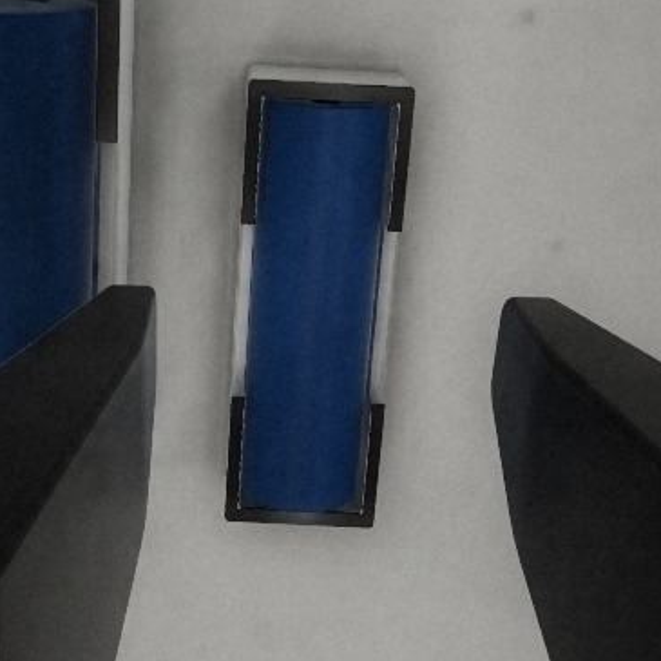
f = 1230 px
What's the depth of the surface at column 504, row 53 in this frame?
Answer: 14.9 cm
the depth at the surface at column 254, row 517?
Answer: 15.3 cm
What's the camera's distance to the surface at column 379, row 368?
Answer: 15.1 cm
Range to the surface at column 109, row 230?
Answer: 13.5 cm
Estimate how far from the lens the surface at column 640, row 93 is.
Answer: 15.2 cm
